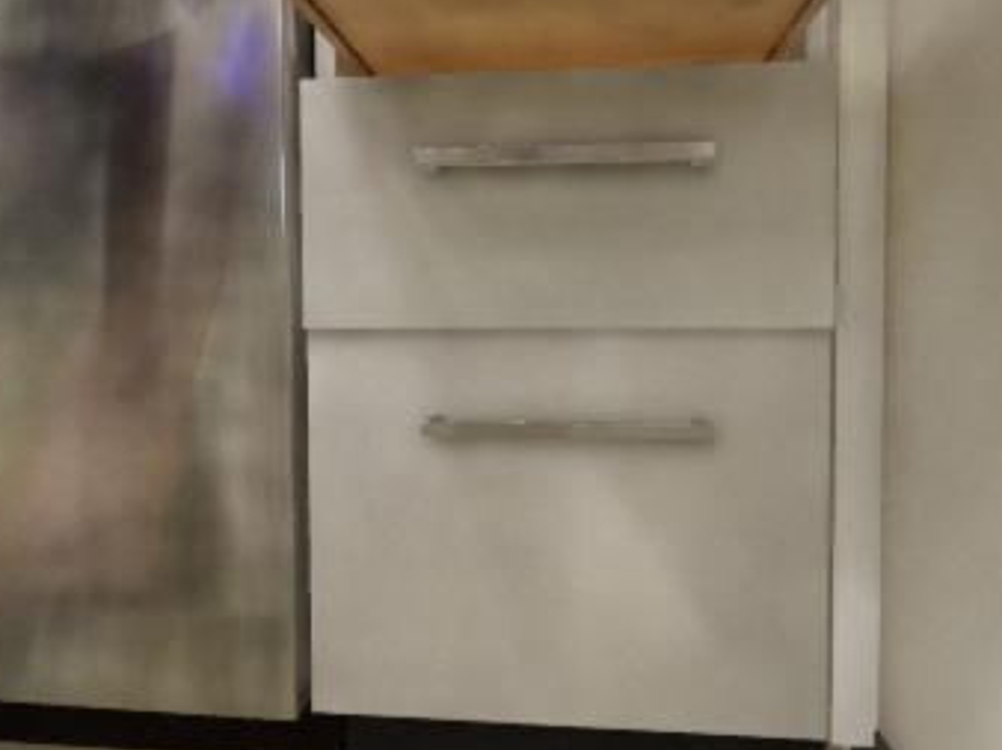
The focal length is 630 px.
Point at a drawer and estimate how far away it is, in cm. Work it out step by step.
Pixel: (440, 188)
Edge pixels: (303, 194), (835, 194)
Size in pixels = 835 - 303 = 532 px
Actual size ≈ 44.6 cm
Depth = focal length * actual size / size in pixels = 630 * 44.6 / 532 = 52.8 cm
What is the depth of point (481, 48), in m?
0.559
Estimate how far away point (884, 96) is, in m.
0.509
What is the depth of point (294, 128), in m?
0.562
